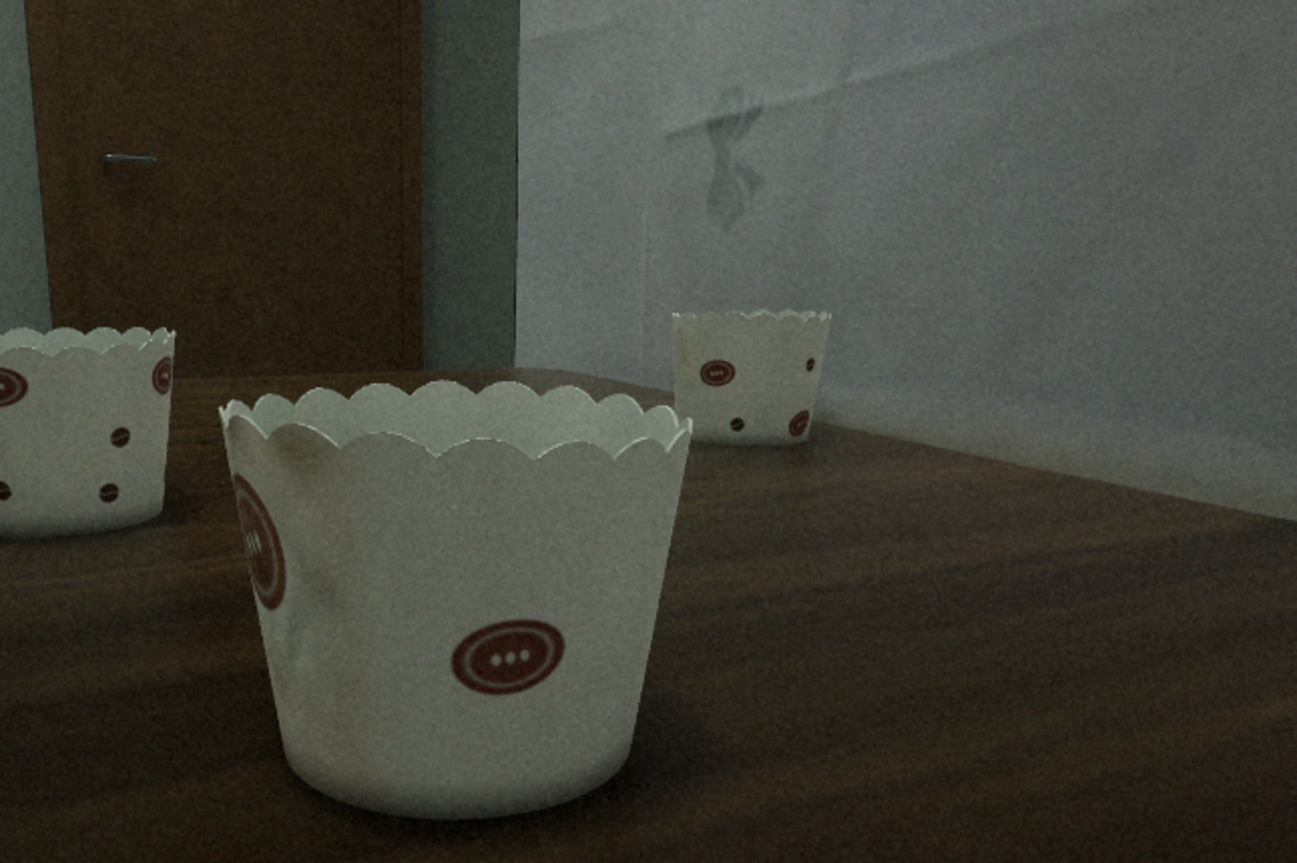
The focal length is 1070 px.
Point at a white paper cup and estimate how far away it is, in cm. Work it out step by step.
Pixel: (757, 362)
Endpoints: (674, 377), (818, 377)
Apparent span = 818 − 674 = 144 px
Actual span ≈ 5.2 cm
Distance from the camera = focal length × actual span ÷ apparent span = 1070 × 5.2 ÷ 144 = 38.6 cm
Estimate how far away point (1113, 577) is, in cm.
23.3
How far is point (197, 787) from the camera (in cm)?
13.5
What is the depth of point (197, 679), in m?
0.169
